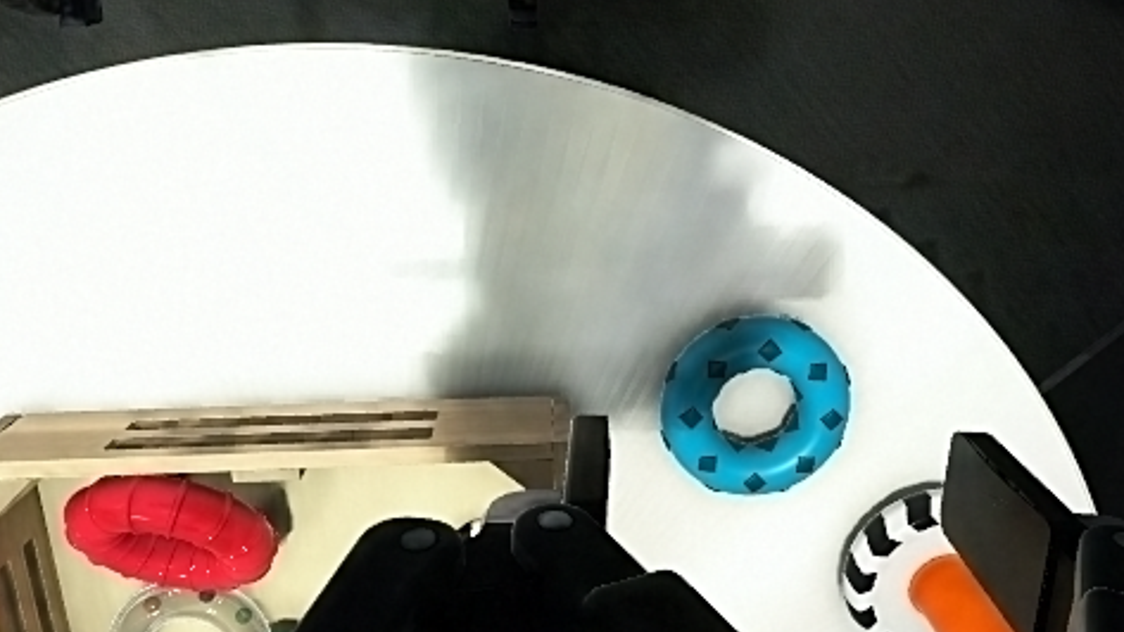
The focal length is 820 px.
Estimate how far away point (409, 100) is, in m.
0.380
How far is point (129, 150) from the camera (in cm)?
37.8
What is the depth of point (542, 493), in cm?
13.2
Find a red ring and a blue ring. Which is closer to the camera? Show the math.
Red ring: at (174, 516), depth: about 35.7 cm
Blue ring: at (695, 435), depth: about 40.5 cm
Comparison: 35.7 < 40.5
Answer: red ring
